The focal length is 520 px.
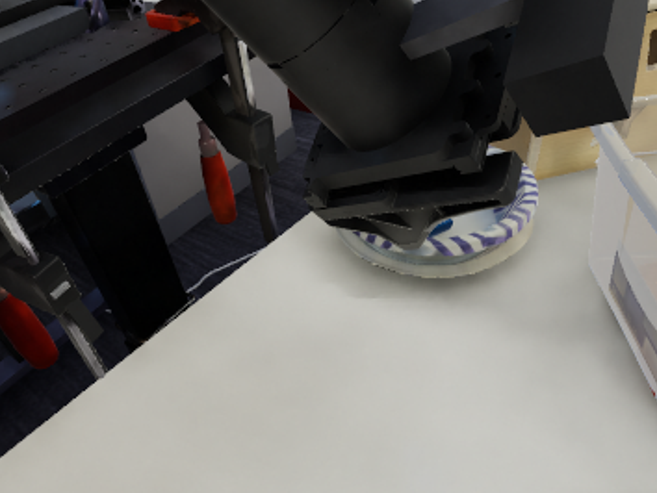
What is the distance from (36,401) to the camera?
1.234 m

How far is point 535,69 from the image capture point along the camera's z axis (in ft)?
0.495

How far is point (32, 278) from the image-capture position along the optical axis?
269mm

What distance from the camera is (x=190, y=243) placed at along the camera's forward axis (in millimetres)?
1701

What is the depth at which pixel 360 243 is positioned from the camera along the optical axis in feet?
1.313

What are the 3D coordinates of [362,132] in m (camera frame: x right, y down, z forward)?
(0.012, -0.046, 0.222)

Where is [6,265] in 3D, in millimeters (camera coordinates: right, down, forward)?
(-185, 12, 277)

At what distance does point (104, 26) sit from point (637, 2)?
0.395m

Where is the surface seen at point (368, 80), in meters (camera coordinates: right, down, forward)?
(0.013, -0.061, 0.202)

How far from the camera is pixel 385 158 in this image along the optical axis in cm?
22.3

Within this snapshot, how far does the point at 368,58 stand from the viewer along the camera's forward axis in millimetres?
197

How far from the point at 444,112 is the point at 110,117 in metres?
0.209

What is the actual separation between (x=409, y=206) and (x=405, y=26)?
0.072 m

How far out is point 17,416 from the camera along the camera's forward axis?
1201mm

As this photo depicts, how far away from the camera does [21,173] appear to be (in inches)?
10.92
